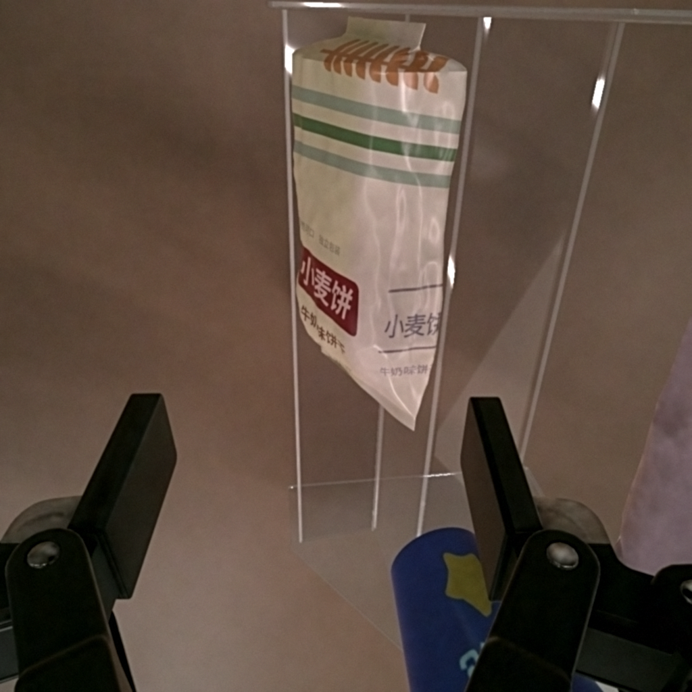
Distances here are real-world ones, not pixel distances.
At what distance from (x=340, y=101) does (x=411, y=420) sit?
134 mm

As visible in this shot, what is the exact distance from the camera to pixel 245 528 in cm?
44.9

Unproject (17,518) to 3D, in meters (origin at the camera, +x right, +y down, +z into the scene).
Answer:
(-0.060, 0.032, 0.106)

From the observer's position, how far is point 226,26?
276mm

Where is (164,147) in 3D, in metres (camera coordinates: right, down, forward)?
(-0.094, -0.103, 0.300)

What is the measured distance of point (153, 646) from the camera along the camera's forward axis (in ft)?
1.670

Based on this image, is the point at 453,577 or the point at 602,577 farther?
the point at 453,577

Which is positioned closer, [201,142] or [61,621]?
[61,621]

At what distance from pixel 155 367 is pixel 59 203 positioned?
0.365 ft

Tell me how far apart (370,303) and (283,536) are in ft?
0.985

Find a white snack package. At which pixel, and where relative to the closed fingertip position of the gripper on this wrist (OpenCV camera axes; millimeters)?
(378, 233), offset (18, -55, 60)

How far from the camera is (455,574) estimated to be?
10.65 inches

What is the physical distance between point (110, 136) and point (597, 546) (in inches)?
11.40

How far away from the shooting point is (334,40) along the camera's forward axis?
22.5cm

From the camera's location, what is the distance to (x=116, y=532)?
0.346 ft

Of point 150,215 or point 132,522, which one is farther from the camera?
point 150,215

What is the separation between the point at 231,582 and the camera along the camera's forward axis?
480mm

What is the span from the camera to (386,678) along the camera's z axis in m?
0.587
